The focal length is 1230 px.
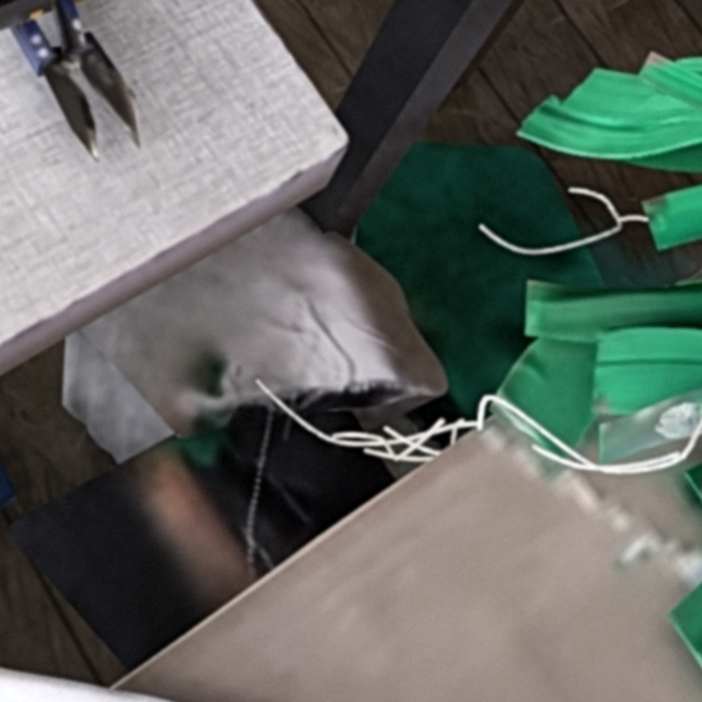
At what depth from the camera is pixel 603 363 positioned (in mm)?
340

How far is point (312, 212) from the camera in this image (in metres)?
0.938

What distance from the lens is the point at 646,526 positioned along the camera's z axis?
335mm

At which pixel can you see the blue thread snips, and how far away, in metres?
[108, 77], 0.382 metres

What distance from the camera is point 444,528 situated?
0.321 m

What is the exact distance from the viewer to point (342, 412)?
878 millimetres

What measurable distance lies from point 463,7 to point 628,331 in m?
0.358

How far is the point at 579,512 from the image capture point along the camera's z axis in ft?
1.088

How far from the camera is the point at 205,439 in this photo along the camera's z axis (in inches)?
32.97

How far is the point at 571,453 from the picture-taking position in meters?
0.327

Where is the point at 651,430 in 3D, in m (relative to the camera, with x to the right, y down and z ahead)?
(0.072, 0.019, 0.314)

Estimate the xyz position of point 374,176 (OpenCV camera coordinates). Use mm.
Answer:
(16, -123, 871)
